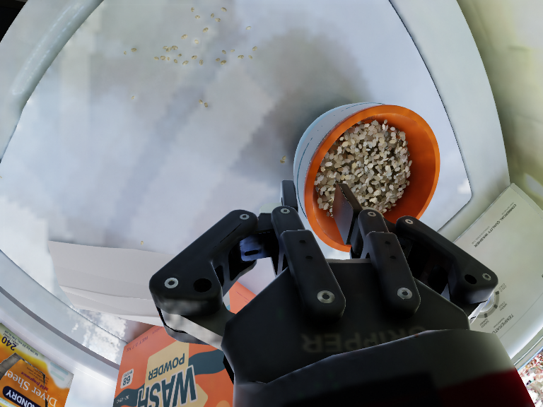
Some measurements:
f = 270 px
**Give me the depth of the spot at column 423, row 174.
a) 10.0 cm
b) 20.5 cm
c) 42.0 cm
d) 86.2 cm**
b

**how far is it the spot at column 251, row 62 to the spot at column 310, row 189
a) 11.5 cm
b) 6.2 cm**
a

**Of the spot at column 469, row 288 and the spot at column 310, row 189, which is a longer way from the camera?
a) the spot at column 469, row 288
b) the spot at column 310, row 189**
b

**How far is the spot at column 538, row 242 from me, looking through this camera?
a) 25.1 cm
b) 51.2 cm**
a

